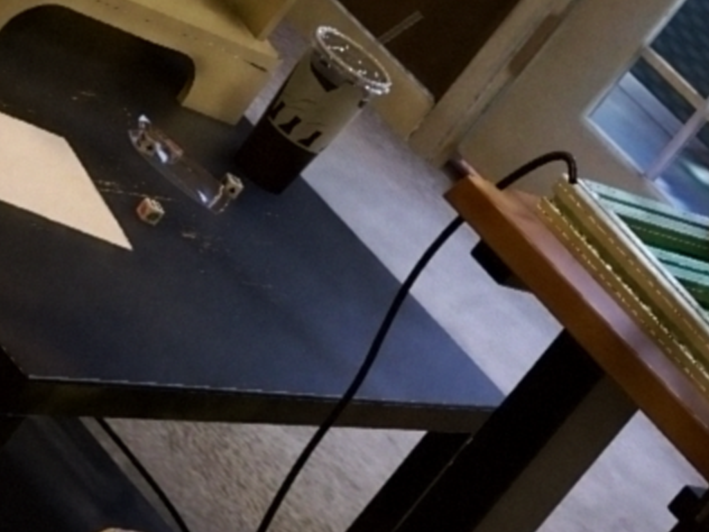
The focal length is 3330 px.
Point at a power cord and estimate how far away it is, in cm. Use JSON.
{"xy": [433, 247], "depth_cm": 265.0}
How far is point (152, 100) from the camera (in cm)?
328.9
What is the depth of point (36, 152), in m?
2.96
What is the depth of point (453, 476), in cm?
282.2
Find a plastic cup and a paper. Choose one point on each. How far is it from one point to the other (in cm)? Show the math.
Plastic cup: pixel (332, 94), depth ≈ 323.6 cm
Paper: pixel (31, 175), depth ≈ 290.8 cm
Difference across the image ≈ 27.8 cm
Depth difference = 323.6 - 290.8 = 32.8 cm
Total distance = sqrt(difference across the image^2 + depth difference^2) = sqrt(27.8^2 + 32.8^2) = 43.0 cm
